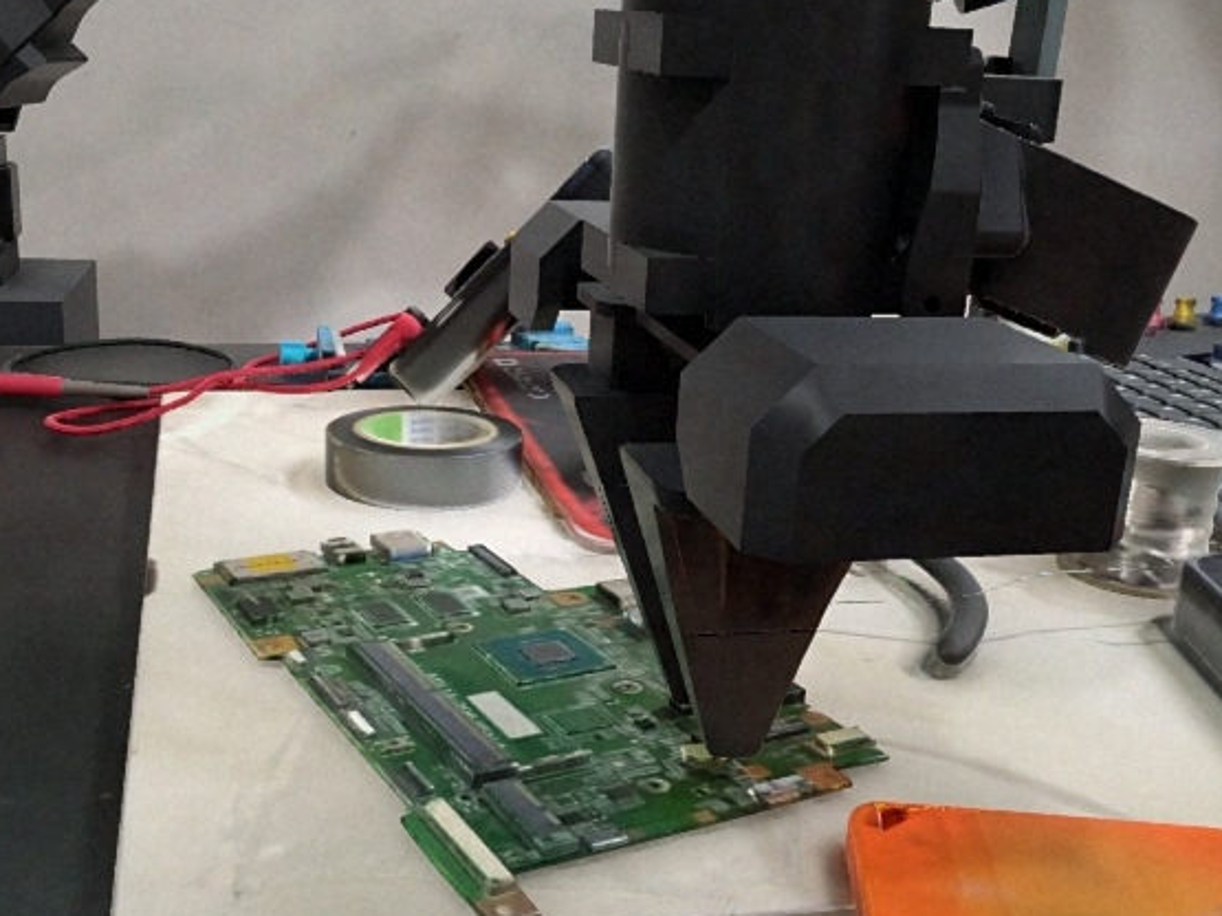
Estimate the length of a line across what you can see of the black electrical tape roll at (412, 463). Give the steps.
True size ~ 6.8 cm
Edge pixels: (323, 458), (524, 458)
Size in the image = 524 - 323 = 201 px
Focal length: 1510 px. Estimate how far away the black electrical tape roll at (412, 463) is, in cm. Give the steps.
Depth = focal length * true size / size in the image = 1510 * 6.8 / 201 = 51.1 cm
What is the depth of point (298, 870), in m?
0.288
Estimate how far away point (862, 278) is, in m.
0.274
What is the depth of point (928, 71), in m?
0.266
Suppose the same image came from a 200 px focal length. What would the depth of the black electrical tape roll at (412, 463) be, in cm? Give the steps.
Depth = focal length * true size / size in the image = 200 * 6.8 / 201 = 6.8 cm
